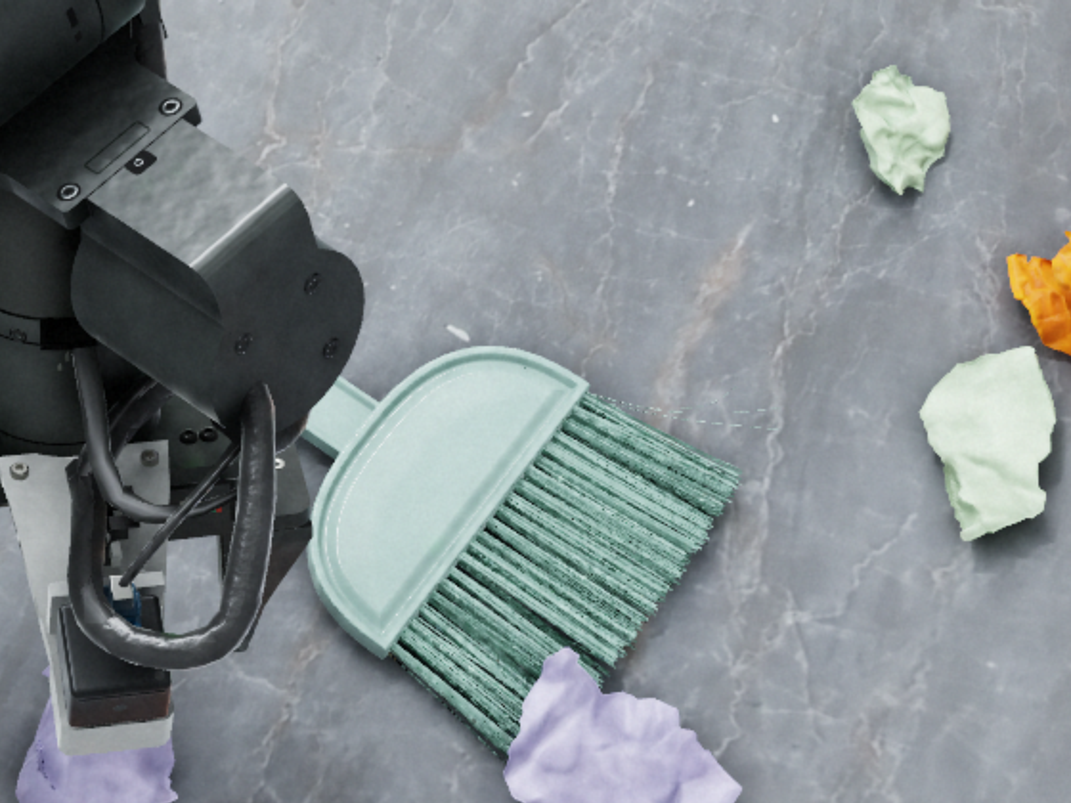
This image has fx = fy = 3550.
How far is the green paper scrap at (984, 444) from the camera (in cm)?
124.2
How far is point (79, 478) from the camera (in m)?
1.008
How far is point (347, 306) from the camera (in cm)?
96.7
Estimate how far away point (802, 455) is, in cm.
121.3
